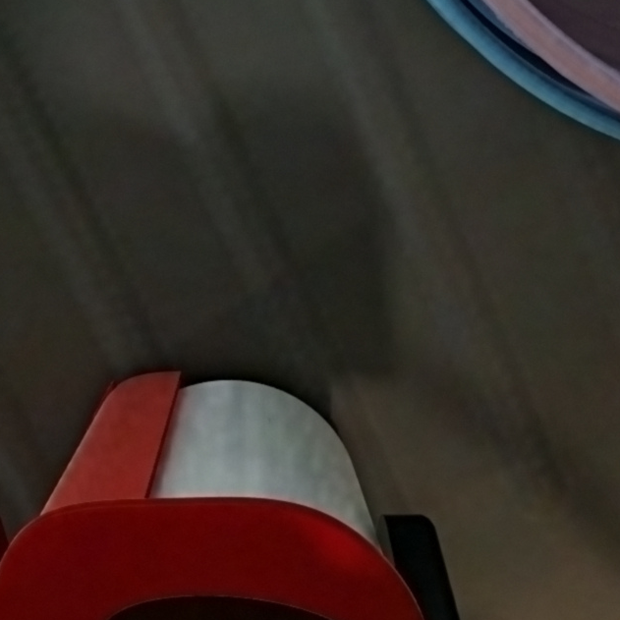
Prompt: From the camera's point of view, is the point at (x=188, y=248) more than 20 centimeters away?
1. Yes
2. No
Response: 2. No

Prompt: how about the point at (x=422, y=268), is it farther than 30 centimeters from the camera
1. No
2. Yes
Response: 1. No

Prompt: What is the distance between the camera and the point at (x=200, y=236)?
1. 8.2 centimeters
2. 12.9 centimeters
Response: 2. 12.9 centimeters

Prompt: need distance the point at (x=200, y=236) to the point at (x=180, y=137)
Response: 1.8 centimeters.

Prompt: Report the depth value at the point at (x=344, y=238).
1. 2.9 centimeters
2. 6.1 centimeters
3. 13.1 centimeters
4. 28.0 centimeters
Response: 3. 13.1 centimeters

Prompt: For this image, is the point at (x=220, y=445) less than 5.7 centimeters away from the camera?
1. Yes
2. No
Response: 2. No

Prompt: How far back from the lens is the point at (x=136, y=279)?
1. 12.9 centimeters
2. 4.5 centimeters
3. 7.6 centimeters
Response: 1. 12.9 centimeters

Prompt: Measure how far the point at (x=422, y=268) and the point at (x=220, y=445) are from each other.
1. 11.5 centimeters
2. 2.4 centimeters
3. 5.2 centimeters
Response: 3. 5.2 centimeters

